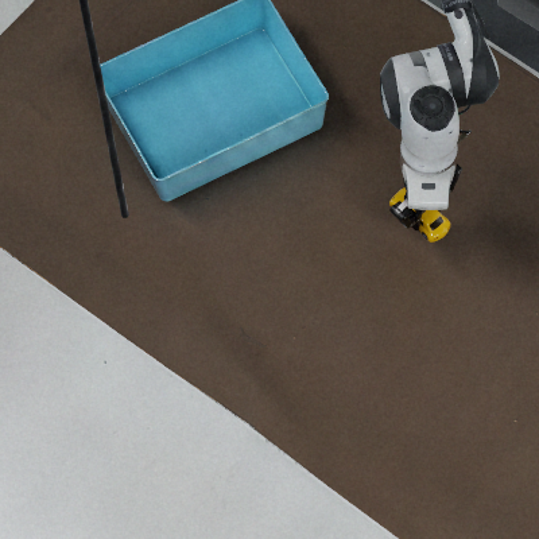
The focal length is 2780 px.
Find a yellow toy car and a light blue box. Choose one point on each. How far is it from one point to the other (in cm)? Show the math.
Yellow toy car: at (431, 220), depth: about 446.8 cm
Light blue box: at (268, 94), depth: about 466.0 cm
Difference in the image plane: about 34.7 cm
Depth difference = 466.0 - 446.8 = 19.2 cm
Distance = sqrt(difference in the image plane^2 + depth difference^2) = sqrt(34.7^2 + 19.2^2) = 39.7 cm
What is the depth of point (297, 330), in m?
4.481
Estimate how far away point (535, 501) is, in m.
4.361
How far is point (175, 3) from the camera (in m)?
4.738
